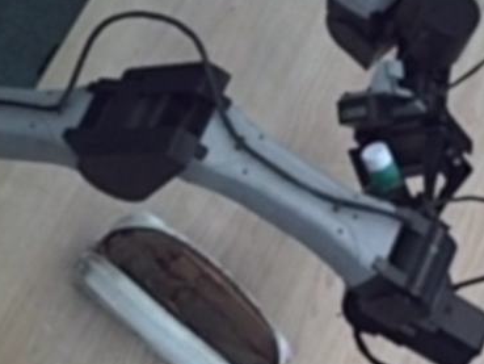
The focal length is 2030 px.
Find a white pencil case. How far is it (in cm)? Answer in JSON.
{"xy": [242, 337], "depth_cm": 196.8}
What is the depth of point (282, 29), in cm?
212.1
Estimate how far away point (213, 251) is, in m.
2.03
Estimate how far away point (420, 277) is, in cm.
165.8
